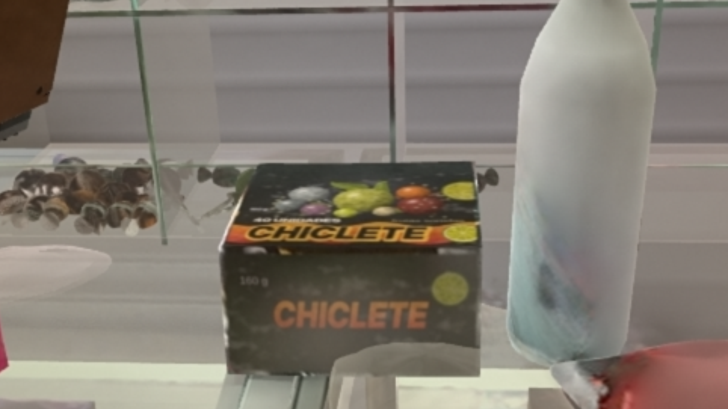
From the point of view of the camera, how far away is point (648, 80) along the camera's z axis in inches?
16.93

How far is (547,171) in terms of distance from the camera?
0.440m

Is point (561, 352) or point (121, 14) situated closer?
point (561, 352)

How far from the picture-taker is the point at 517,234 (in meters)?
0.469

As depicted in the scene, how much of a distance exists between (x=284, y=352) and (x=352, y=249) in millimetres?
67

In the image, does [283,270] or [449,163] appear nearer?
[283,270]

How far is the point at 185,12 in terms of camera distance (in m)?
0.565

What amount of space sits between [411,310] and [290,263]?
0.206ft

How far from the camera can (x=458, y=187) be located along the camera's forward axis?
0.519 metres

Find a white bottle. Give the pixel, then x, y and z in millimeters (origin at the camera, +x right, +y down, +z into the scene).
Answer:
(567, 307), at (97, 49, 460)

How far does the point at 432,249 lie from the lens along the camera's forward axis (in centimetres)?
45.0

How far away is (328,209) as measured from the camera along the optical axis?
497 millimetres

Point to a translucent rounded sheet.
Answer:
[33, 276]

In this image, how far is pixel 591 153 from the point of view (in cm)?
42.9

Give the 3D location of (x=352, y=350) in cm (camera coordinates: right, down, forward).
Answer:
(-0.6, 7.3, 47.3)

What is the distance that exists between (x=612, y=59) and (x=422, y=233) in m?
0.120

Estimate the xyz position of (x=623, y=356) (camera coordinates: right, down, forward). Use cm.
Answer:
(12.6, 7.4, 46.5)

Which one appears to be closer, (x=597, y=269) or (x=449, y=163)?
(x=597, y=269)

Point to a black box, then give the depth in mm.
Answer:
(351,240), 460 mm

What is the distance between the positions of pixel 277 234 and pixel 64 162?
298mm
